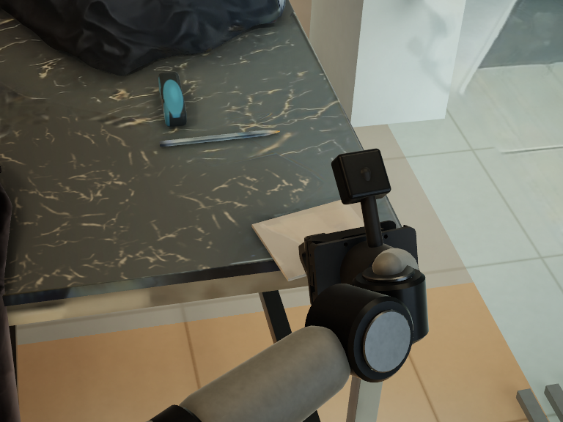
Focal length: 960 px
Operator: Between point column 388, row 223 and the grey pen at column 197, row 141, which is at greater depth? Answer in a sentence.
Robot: Ranking point column 388, row 223 and the grey pen at column 197, row 141 by depth, the farther comes out as the grey pen at column 197, row 141.
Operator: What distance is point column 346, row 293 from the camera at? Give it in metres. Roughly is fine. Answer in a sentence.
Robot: From where the picture was taken, point column 346, row 293 is about 0.71 m away.
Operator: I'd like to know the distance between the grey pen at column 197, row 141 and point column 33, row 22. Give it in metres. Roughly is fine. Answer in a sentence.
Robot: The 3D distance between the grey pen at column 197, row 141 and point column 33, row 22 comes to 0.34 m.
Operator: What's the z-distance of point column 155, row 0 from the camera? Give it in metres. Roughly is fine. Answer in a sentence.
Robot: Point column 155, row 0 lies at roughly 1.27 m from the camera.
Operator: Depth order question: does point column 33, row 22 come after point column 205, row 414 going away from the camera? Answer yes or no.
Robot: yes
